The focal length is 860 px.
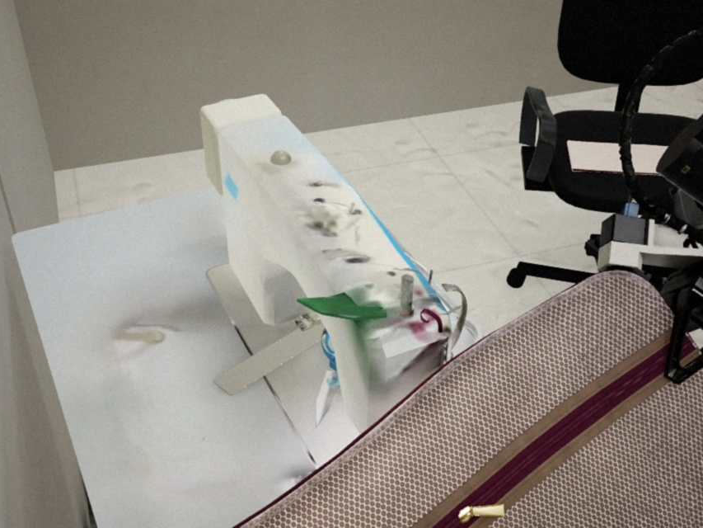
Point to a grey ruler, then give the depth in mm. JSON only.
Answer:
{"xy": [280, 355], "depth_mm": 1077}

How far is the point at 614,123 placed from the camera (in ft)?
7.166

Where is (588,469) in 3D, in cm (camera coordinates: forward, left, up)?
(68.0, -18.8, -16.3)

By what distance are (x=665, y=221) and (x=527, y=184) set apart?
135.6 cm

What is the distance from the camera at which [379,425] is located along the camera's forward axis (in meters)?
0.646

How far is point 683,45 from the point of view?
28.13 inches

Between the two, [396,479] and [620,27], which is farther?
[620,27]

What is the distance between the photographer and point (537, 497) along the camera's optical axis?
2.169ft

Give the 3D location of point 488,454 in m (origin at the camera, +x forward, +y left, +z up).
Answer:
(0.662, -0.105, -0.147)

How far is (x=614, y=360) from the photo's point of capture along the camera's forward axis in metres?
0.713

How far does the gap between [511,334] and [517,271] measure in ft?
5.739

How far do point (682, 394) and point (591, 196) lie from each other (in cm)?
128.3

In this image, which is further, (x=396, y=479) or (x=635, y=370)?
(x=635, y=370)

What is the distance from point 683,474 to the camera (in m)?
0.698

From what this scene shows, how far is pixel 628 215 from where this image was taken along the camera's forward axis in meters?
0.737

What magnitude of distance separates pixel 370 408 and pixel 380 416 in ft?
0.040

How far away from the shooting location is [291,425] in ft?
3.250

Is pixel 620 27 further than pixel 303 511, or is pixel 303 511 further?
pixel 620 27
